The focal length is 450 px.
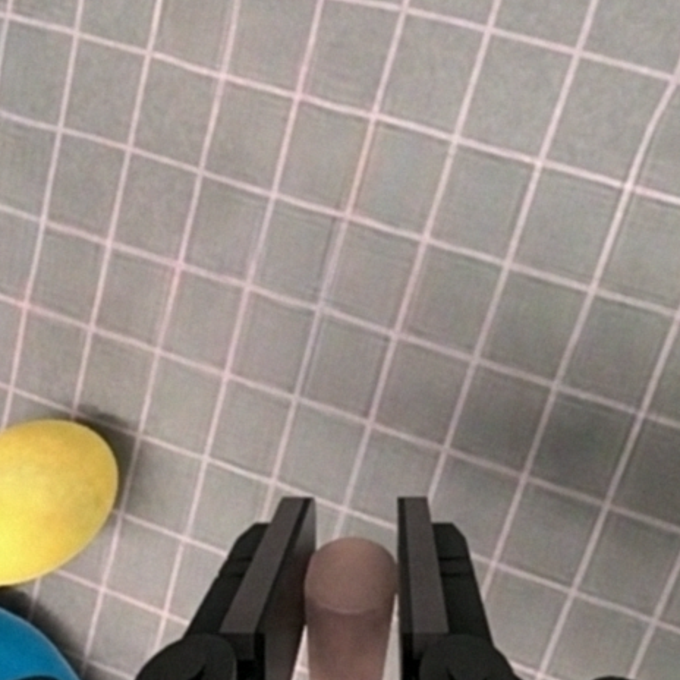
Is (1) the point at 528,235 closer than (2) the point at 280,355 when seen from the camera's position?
Yes

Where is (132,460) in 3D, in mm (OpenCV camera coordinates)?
(-104, 58, 266)

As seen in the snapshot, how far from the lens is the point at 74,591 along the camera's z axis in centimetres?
29.8

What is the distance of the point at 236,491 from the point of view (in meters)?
0.26

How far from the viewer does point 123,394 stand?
0.843 feet

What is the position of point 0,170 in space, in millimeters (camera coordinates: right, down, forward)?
(-170, -91, 240)

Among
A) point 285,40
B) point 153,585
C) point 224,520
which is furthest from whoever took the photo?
point 153,585

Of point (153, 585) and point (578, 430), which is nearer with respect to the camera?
point (578, 430)

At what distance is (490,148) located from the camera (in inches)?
6.98

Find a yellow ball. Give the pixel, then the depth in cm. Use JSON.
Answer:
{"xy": [53, 488], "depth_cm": 21.7}

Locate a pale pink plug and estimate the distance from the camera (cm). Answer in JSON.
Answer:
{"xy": [355, 660], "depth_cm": 9.8}

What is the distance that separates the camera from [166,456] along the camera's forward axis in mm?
260

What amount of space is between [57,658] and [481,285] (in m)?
0.30

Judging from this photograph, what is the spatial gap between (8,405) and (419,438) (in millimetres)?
223

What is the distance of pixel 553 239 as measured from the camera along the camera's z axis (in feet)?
0.59

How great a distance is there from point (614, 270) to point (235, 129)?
7.26 inches

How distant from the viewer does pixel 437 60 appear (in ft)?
0.57

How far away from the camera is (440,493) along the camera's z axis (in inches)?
8.94

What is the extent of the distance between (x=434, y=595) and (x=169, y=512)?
22.2 cm
